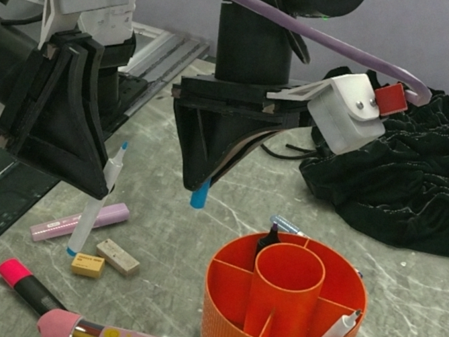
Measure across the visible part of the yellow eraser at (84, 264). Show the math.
Real size ≈ 3.5 cm
Edge pixels: (72, 262), (103, 269)
Size in pixels = sqrt((103 - 72)^2 + (269 - 262)^2) = 32 px
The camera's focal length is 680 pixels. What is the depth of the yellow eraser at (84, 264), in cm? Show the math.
Depth = focal length * real size / size in pixels = 680 * 3.5 / 32 = 74.4 cm
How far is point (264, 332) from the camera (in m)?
0.593
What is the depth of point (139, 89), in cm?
103.8
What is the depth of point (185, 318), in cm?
72.0
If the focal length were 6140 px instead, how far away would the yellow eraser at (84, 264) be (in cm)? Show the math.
Depth = focal length * real size / size in pixels = 6140 * 3.5 / 32 = 671.6 cm
